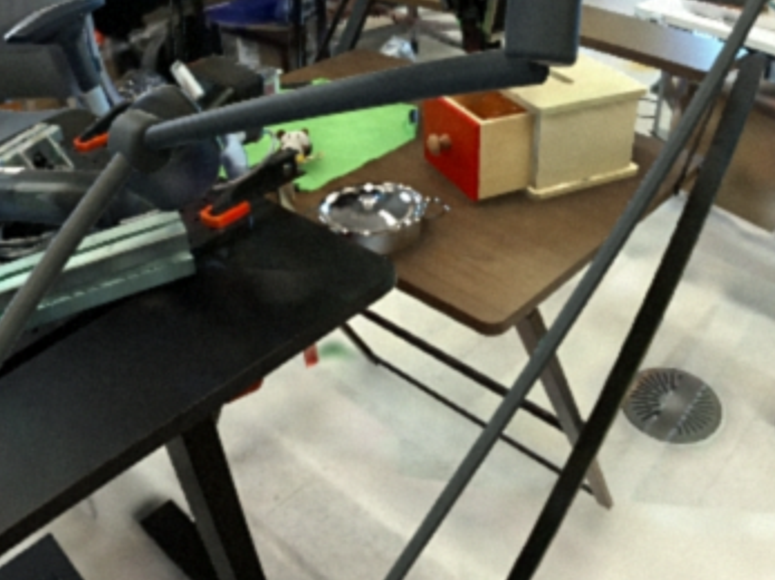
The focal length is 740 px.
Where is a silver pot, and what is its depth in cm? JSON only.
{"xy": [405, 239], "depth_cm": 70.1}
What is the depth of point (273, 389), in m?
1.569
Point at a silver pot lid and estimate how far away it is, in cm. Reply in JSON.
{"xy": [387, 204], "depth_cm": 71.6}
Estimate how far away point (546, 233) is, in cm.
73.0
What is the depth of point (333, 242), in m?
0.605
